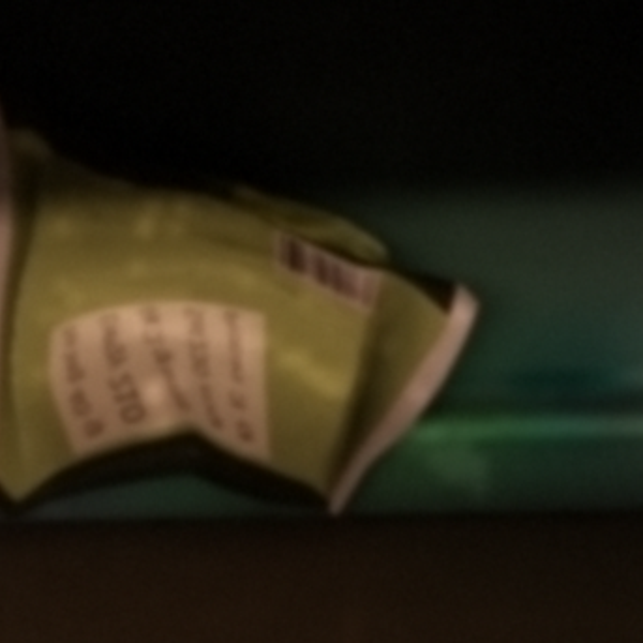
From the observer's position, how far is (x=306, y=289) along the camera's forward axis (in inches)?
9.92

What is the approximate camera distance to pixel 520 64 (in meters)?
0.280

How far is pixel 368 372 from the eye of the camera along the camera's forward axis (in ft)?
0.919

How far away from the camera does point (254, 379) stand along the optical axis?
0.265 m

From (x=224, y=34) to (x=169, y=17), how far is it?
0.023 metres

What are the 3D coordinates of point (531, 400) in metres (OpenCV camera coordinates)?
(0.104, 0.040, 0.315)

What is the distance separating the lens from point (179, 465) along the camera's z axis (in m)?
0.304

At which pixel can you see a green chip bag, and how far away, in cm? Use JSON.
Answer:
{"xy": [278, 332], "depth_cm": 25.5}

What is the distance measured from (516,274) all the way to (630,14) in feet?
0.365

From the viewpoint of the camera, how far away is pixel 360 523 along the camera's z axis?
32.6 centimetres

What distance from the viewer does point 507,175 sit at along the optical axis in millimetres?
291

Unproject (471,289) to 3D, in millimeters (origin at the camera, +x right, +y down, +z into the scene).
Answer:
(70, -13, 303)

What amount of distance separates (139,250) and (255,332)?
2.16 inches

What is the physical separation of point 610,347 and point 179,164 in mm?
217

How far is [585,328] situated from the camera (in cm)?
30.5
